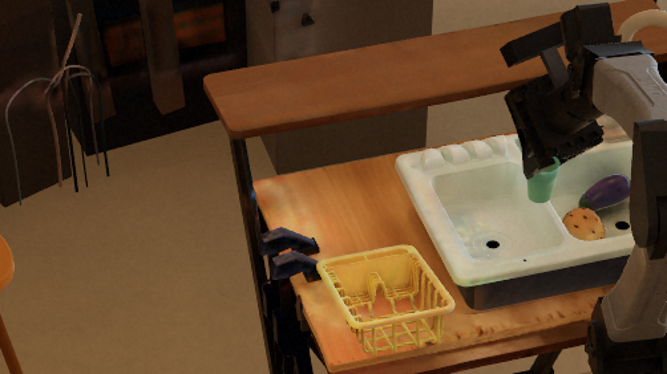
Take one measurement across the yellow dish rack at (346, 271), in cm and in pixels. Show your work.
Real size ≈ 13.4 cm
Opposite edges: (340, 309), (446, 289)
Size in the image = √((446 - 340)² + (309 - 289)²) = 108 px
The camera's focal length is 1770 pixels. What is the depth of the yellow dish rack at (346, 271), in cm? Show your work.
Distance from the camera = focal length · real size / size in the image = 1770 · 13.4 / 108 = 219.6 cm
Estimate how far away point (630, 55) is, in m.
1.921
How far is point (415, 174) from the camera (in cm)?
231.0
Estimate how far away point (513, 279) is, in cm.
219.6
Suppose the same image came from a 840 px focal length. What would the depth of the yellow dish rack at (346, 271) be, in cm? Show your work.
Distance from the camera = focal length · real size / size in the image = 840 · 13.4 / 108 = 104.2 cm
